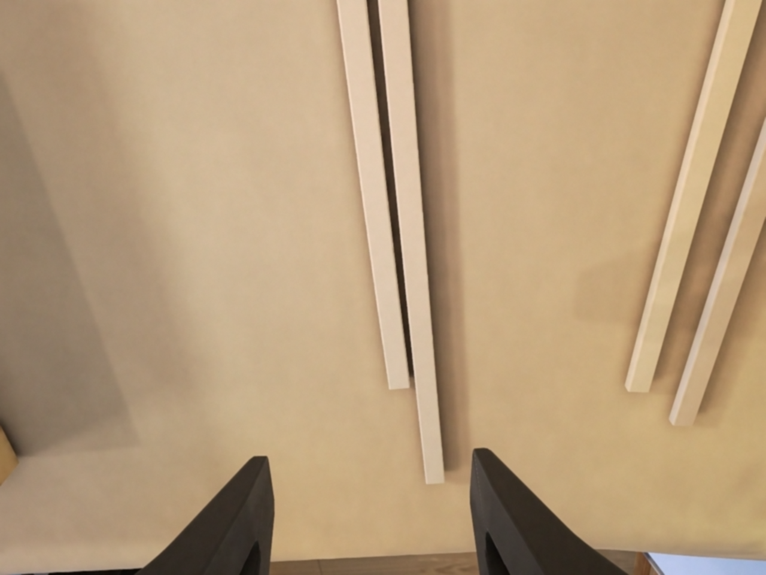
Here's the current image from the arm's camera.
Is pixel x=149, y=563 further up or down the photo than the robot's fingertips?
down
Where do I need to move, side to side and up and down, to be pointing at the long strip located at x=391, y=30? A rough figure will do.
1 cm to the right; 8 cm up
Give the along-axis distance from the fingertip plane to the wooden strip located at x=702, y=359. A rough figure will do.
approximately 4 cm
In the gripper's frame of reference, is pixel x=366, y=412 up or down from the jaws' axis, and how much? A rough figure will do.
3 cm down
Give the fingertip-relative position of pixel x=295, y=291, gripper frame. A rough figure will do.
2 cm to the left; 1 cm up; 5 cm forward
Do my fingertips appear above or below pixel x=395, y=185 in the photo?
below
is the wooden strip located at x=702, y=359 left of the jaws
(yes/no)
no
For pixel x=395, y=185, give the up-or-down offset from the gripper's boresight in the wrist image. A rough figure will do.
4 cm up
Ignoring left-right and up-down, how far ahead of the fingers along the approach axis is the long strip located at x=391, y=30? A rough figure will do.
approximately 5 cm
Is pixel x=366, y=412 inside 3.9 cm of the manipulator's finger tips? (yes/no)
no
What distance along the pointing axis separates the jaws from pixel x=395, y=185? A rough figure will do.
approximately 5 cm
